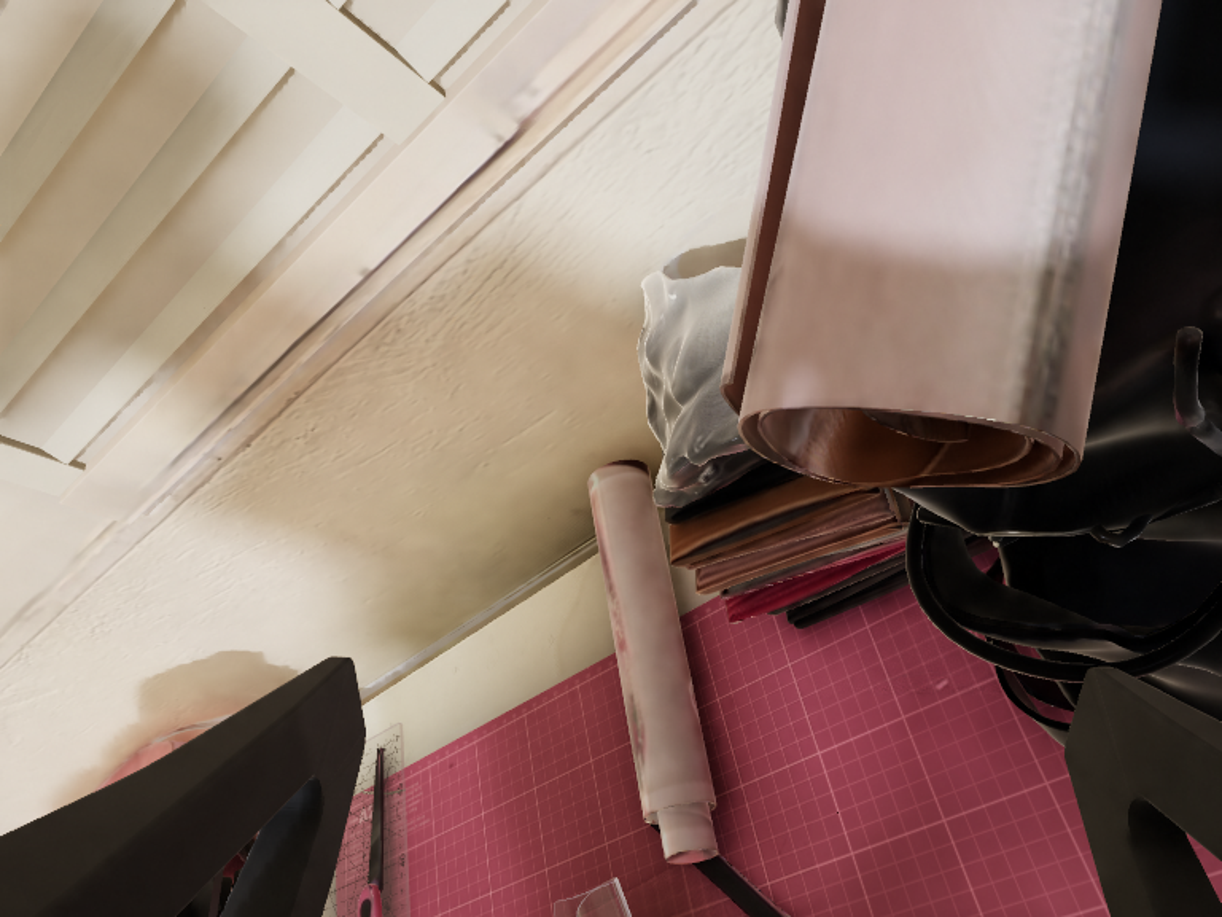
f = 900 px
**How far away from the viewer does the folded tan sheet located at <700, 534> sit, in centimetres? Tell me briefly.**
It's about 43.5 centimeters away.

**What length does the pale pink rolled sheet located at <664, 792> have, in centimetres? Tell me briefly.**
About 24.5 centimeters, I think.

**How wide does the hand have to open to take the pale pink rolled sheet located at <664, 792>, in centimetres? Tell me briefly.**
I'd estimate 4.0 centimeters.

**please estimate depth for the folded reddish-brown sheet located at <883, 505>
(in centimetres) Tell me briefly.**
It's about 38.6 centimeters away.

